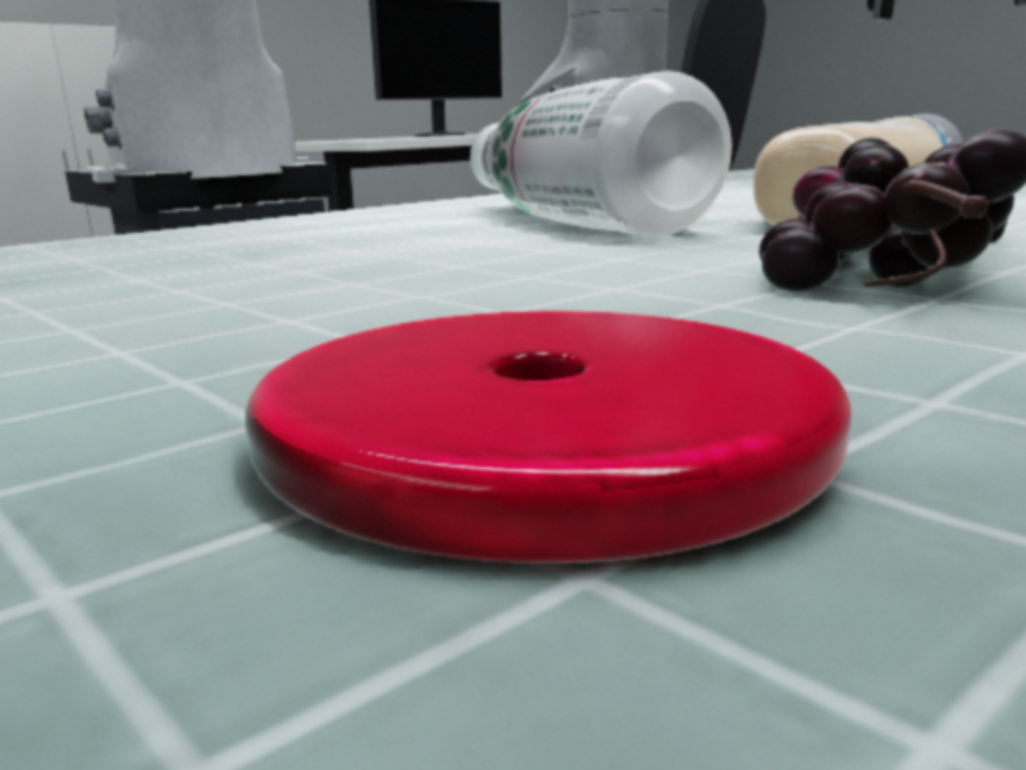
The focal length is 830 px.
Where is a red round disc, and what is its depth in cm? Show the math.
Position in the image: (644, 396)
Opposite edges: (247, 436), (848, 436)
Size in the image = 848 - 247 = 601 px
Real size ~ 8.2 cm
Distance = focal length * real size / size in the image = 830 * 8.2 / 601 = 11.3 cm
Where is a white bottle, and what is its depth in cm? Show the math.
Position in the image: (656, 185)
Opposite edges: (607, 79), (607, 230)
Size in the image = 230 - 79 = 151 px
Real size ~ 6.7 cm
Distance = focal length * real size / size in the image = 830 * 6.7 / 151 = 36.8 cm
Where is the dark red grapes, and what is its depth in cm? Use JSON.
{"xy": [857, 216], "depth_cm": 23.5}
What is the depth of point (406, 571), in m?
0.100
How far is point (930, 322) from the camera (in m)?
0.213
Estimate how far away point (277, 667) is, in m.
0.083
